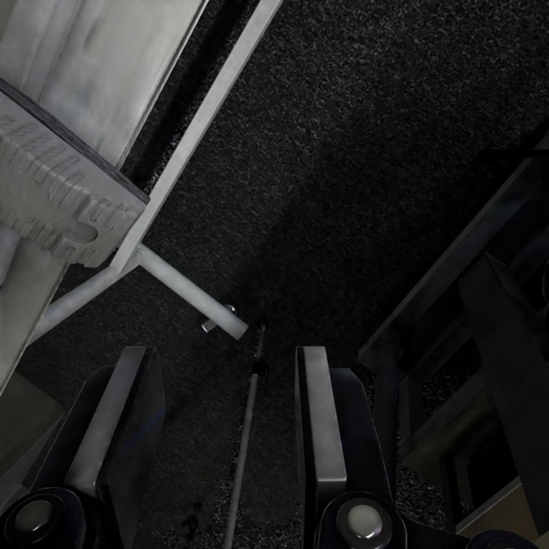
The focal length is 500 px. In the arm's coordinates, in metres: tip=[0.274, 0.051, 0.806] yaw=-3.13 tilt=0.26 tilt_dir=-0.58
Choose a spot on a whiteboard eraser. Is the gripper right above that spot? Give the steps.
Whiteboard eraser: at (81, 186)
Spot straight below the gripper: (373, 116)
Error right in the image ≈ -0.148 m
Error up in the image ≈ 0.004 m
Image right, in the arm's axes = (cos(yaw), sin(yaw)) = (cos(-3.13), sin(-3.13)) = (-1.000, -0.012)
Image up, in the arm's axes = (-sin(yaw), cos(yaw)) = (0.012, -1.000)
Move = error right × image right + error up × image up = -0.148 × (-1.000, -0.012) + 0.004 × (0.012, -1.000) = (0.148, -0.002) m
Target = tip + move = (0.274, 0.051) + (0.148, -0.002) = (0.422, 0.049) m
Length of the move = √(0.148² + (-0.002)²) = 0.148 m
Lined up (within 0.02 m)? 0.148 ≥ 0.02, so no
